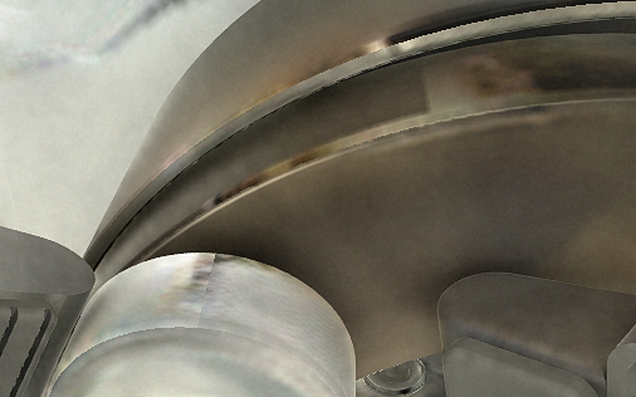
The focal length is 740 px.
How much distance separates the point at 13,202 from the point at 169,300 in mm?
126

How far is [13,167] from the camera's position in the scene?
182 millimetres

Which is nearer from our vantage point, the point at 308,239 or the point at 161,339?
the point at 161,339

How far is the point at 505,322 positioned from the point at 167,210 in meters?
0.05

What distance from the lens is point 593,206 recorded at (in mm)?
95

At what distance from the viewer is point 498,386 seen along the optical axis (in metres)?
0.08

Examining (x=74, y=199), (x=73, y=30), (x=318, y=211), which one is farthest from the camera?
(x=74, y=199)

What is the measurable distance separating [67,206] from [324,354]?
12.5 cm

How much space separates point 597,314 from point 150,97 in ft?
0.38

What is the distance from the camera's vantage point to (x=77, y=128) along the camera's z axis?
17.5 centimetres

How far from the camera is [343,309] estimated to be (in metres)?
0.11

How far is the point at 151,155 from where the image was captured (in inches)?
5.00

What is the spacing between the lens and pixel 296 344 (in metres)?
0.08

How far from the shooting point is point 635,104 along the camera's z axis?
0.285 ft

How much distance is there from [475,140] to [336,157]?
0.056 ft

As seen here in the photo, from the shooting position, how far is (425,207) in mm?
96

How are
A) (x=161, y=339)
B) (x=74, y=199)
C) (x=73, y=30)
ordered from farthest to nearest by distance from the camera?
(x=74, y=199) > (x=73, y=30) > (x=161, y=339)

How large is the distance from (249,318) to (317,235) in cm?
2.3

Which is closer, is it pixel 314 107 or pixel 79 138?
pixel 314 107

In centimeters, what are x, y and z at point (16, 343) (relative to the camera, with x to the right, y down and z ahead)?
(-3.2, 1.6, 7.7)

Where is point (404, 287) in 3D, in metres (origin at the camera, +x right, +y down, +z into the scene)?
(0.012, 0.013, 0.104)

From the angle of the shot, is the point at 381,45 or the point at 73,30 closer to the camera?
the point at 381,45

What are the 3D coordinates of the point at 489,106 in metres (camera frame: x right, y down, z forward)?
(0.020, -0.011, 0.089)
